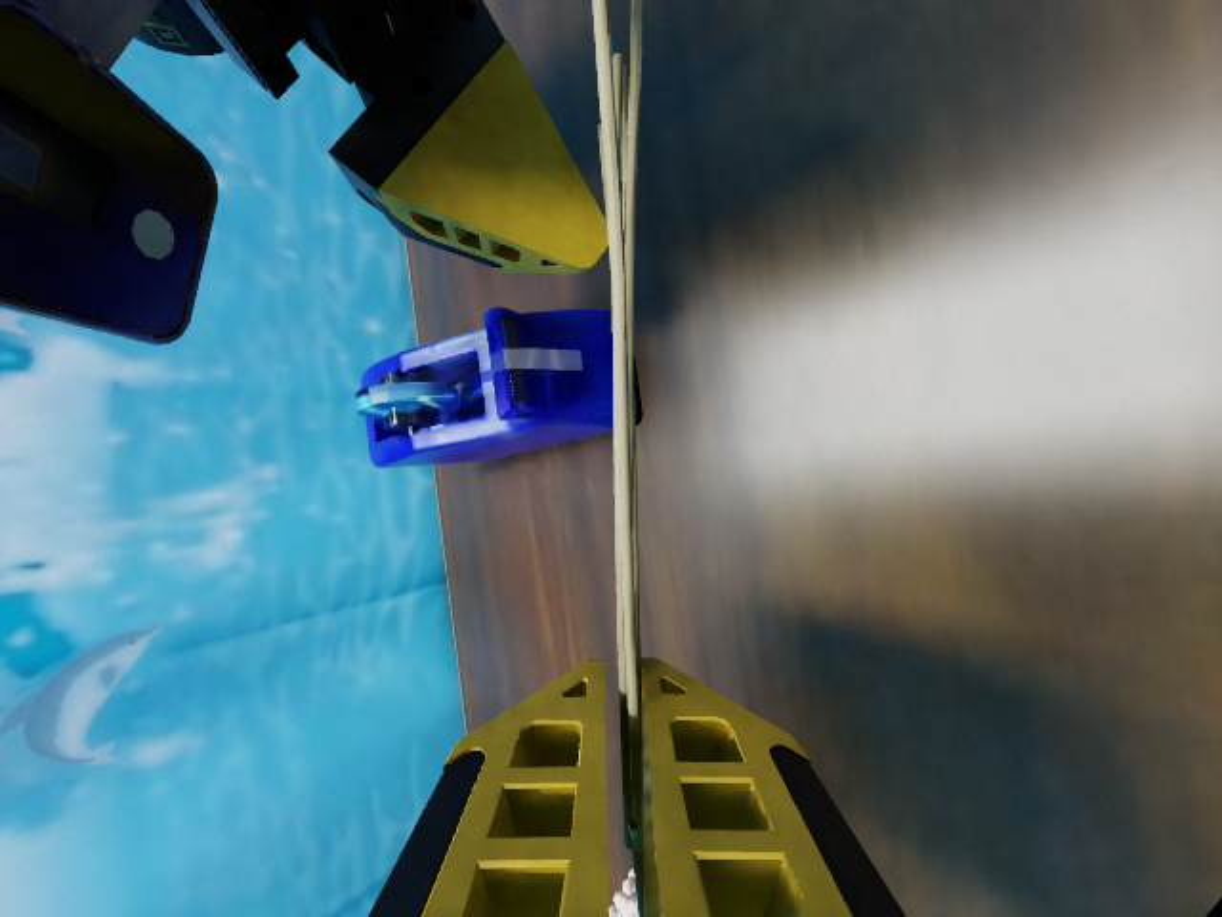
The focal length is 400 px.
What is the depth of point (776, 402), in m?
0.147
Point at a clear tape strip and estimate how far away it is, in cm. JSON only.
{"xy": [543, 356], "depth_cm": 14.8}
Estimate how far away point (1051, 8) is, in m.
0.097
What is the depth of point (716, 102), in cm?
15.3
